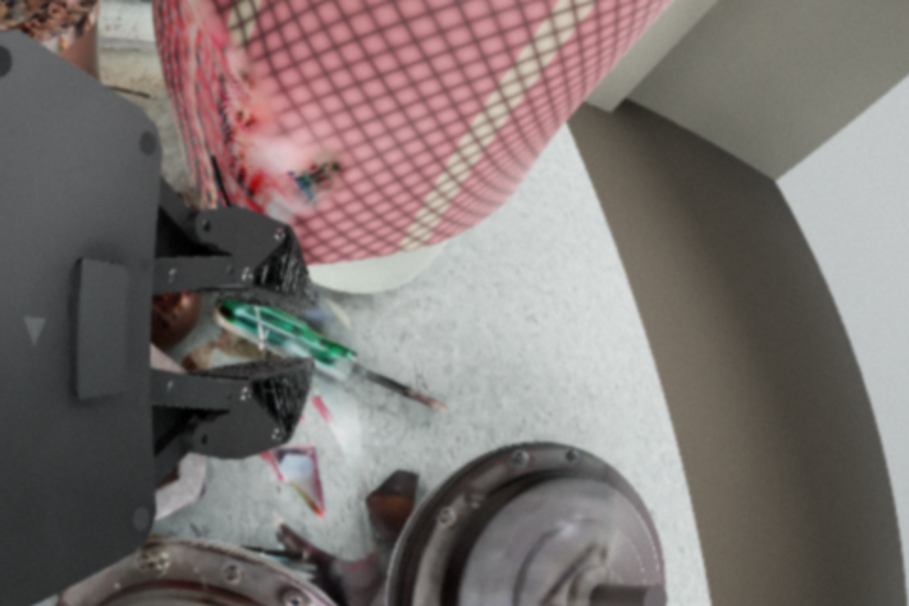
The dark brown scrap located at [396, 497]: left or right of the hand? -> Right
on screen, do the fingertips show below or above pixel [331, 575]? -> Above
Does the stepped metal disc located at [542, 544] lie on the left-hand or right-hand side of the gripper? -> Right
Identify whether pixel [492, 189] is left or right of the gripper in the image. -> Right
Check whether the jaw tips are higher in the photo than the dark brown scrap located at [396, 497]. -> Yes
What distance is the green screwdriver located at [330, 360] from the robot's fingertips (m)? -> 0.089 m
